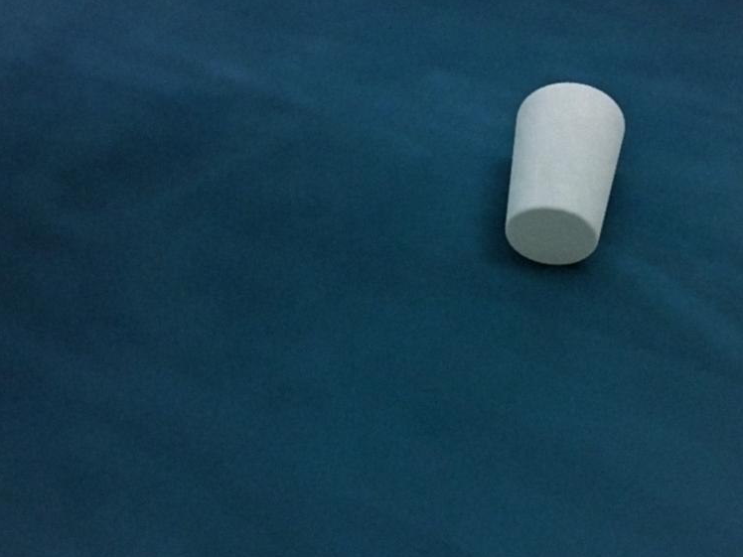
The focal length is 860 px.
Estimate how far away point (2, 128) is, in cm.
18.7
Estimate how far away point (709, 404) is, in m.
0.132
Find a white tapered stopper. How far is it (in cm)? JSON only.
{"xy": [585, 146], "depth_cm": 14.5}
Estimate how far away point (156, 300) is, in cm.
15.3
